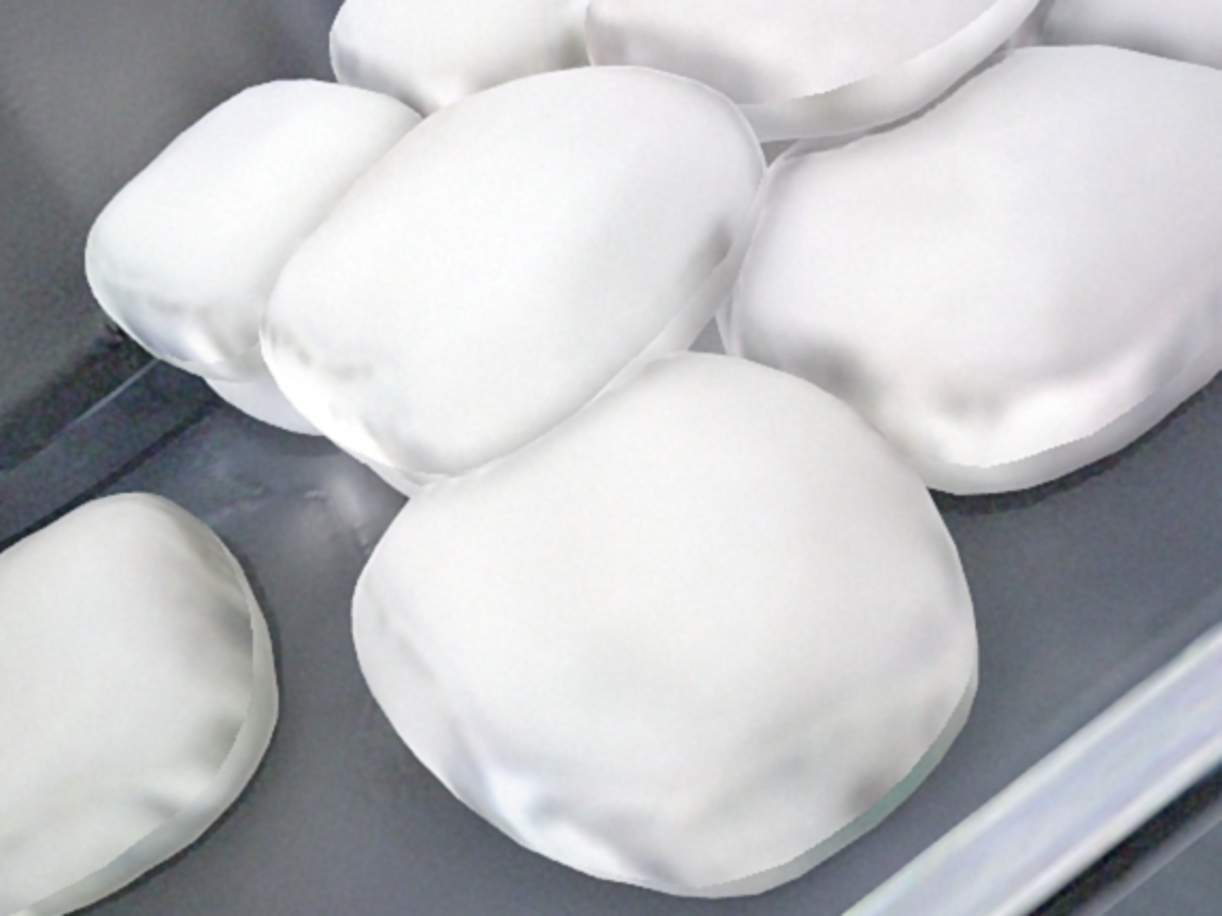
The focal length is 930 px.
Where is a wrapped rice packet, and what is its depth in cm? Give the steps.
Pixel: (508, 205)
Endpoints: (284, 394), (748, 120)
Size in the image = √((748 - 284)² + (394 - 120)²) = 539 px
True size ≈ 10.3 cm
Distance = focal length × true size / size in the image = 930 × 10.3 / 539 = 17.8 cm
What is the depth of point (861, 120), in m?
0.169
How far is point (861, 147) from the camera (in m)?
0.171
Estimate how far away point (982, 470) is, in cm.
14.8
